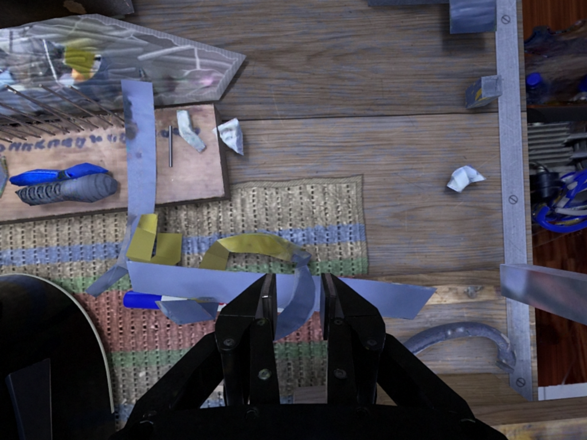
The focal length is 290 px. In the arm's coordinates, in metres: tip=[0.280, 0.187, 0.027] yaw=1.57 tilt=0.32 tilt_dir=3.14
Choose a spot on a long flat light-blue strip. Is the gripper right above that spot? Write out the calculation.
Long flat light-blue strip: at (236, 283)
Spot straight below the gripper: (297, 281)
Error right in the image ≈ -0.043 m
Error up in the image ≈ -0.002 m
Image right, in the arm's axes = (cos(yaw), sin(yaw)) = (cos(1.57), sin(1.57)) = (0.001, 1.000)
Image up, in the arm's axes = (-sin(yaw), cos(yaw)) = (-1.000, 0.001)
Move = error right × image right + error up × image up = -0.043 × (0.001, 1.000) + (-0.002) × (-1.000, 0.001) = (0.002, -0.043) m
Target = tip + move = (0.280, 0.187) + (0.002, -0.043) = (0.282, 0.144) m
Distance to move = √(0.002² + (-0.043)²) = 0.043 m
Lined up (within 0.02 m)? 0.043 ≥ 0.02, so no
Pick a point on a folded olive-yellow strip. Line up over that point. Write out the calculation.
Folded olive-yellow strip: at (173, 248)
Spot straight below the gripper: (297, 281)
Error right in the image ≈ -0.101 m
Error up in the image ≈ 0.020 m
Image right, in the arm's axes = (cos(yaw), sin(yaw)) = (cos(1.57), sin(1.57)) = (0.001, 1.000)
Image up, in the arm's axes = (-sin(yaw), cos(yaw)) = (-1.000, 0.001)
Move = error right × image right + error up × image up = -0.101 × (0.001, 1.000) + 0.020 × (-1.000, 0.001) = (-0.020, -0.101) m
Target = tip + move = (0.280, 0.187) + (-0.020, -0.101) = (0.260, 0.086) m
Distance to move = √((-0.020)² + (-0.101)²) = 0.103 m
Lined up before moving (within 0.02 m)? 0.103 ≥ 0.02, so no
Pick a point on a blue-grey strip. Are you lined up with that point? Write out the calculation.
Blue-grey strip: at (140, 175)
Spot straight below the gripper: (297, 281)
Error right in the image ≈ -0.113 m
Error up in the image ≈ 0.075 m
Image right, in the arm's axes = (cos(yaw), sin(yaw)) = (cos(1.57), sin(1.57)) = (0.001, 1.000)
Image up, in the arm's axes = (-sin(yaw), cos(yaw)) = (-1.000, 0.001)
Move = error right × image right + error up × image up = -0.113 × (0.001, 1.000) + 0.075 × (-1.000, 0.001) = (-0.075, -0.113) m
Target = tip + move = (0.280, 0.187) + (-0.075, -0.113) = (0.205, 0.074) m
Distance to move = √((-0.075)² + (-0.113)²) = 0.136 m
Lined up (within 0.02 m)? 0.136 ≥ 0.02, so no
